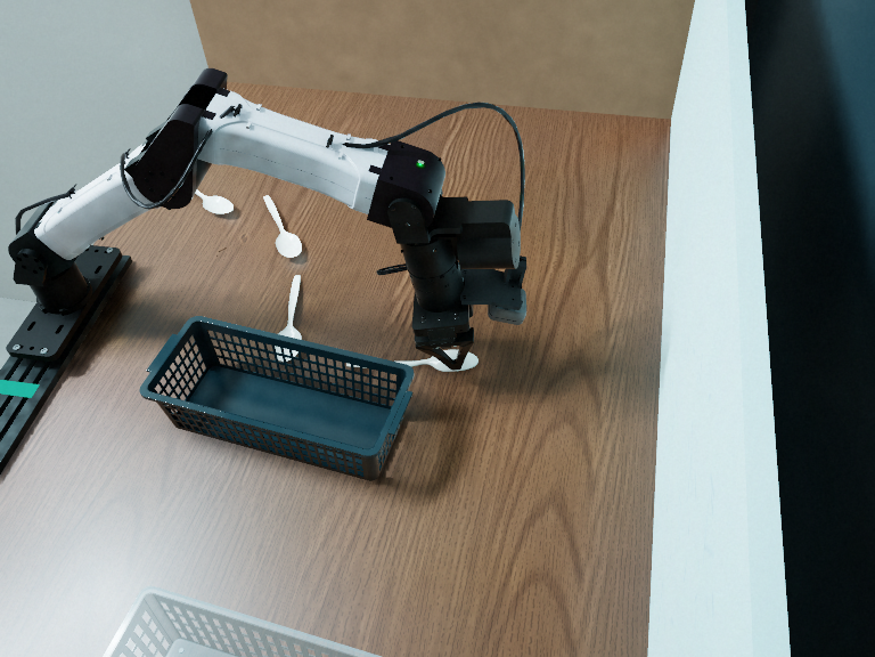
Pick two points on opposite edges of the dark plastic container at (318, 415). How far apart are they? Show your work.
True size ≈ 13.7 cm
Edges: (260, 450), (290, 337)
Size in pixels = √((290 - 260)² + (450 - 337)²) = 117 px
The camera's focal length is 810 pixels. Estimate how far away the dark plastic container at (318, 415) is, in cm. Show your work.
Depth = focal length · true size / size in pixels = 810 · 13.7 / 117 = 94.8 cm
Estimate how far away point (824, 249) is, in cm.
93.2
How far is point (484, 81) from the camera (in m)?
1.389
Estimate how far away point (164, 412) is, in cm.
95.7
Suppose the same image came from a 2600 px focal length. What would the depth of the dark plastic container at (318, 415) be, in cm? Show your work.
Depth = focal length · true size / size in pixels = 2600 · 13.7 / 117 = 304.4 cm
